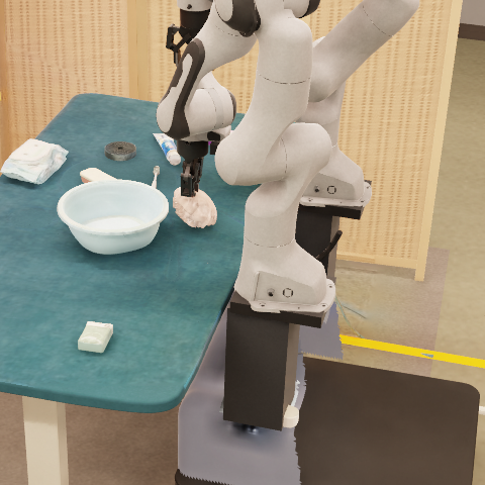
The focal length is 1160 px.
(1) Could a parallel gripper set to 40cm close around the pale blue basin seen at column 91, row 218?
(A) Yes
(B) No
Solution: A
